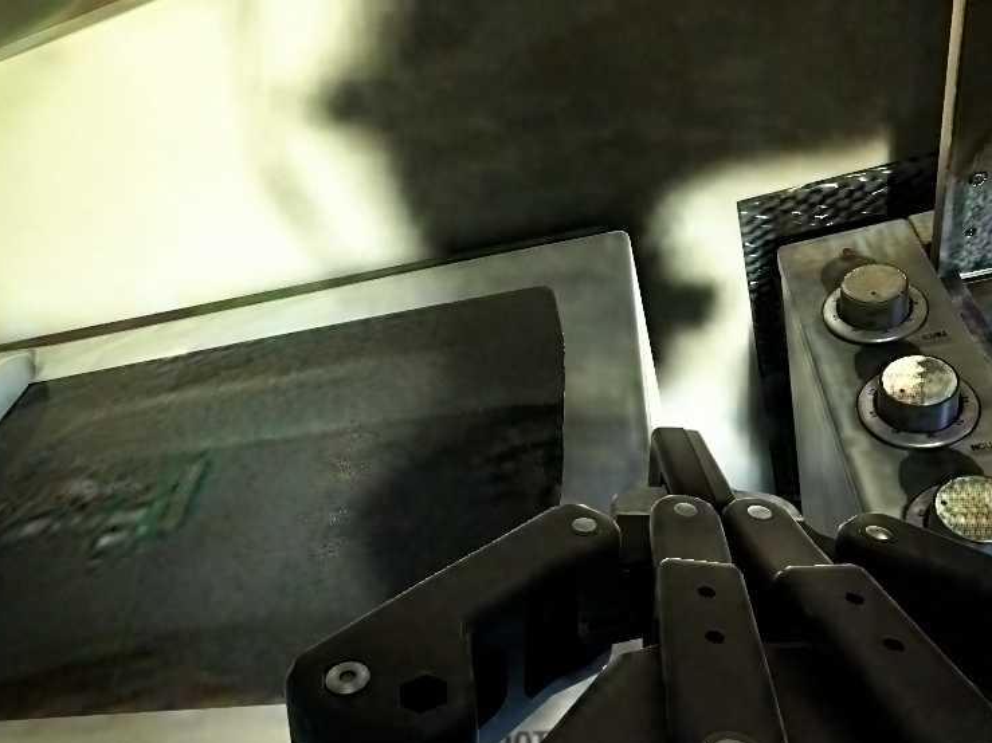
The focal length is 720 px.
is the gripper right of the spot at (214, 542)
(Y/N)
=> Y.
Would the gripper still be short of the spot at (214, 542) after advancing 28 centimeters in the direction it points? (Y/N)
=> N.
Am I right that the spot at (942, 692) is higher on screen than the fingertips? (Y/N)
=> N.
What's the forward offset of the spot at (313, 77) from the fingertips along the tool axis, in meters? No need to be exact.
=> 0.24
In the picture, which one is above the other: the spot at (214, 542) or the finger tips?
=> The finger tips.
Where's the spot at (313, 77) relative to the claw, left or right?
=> left
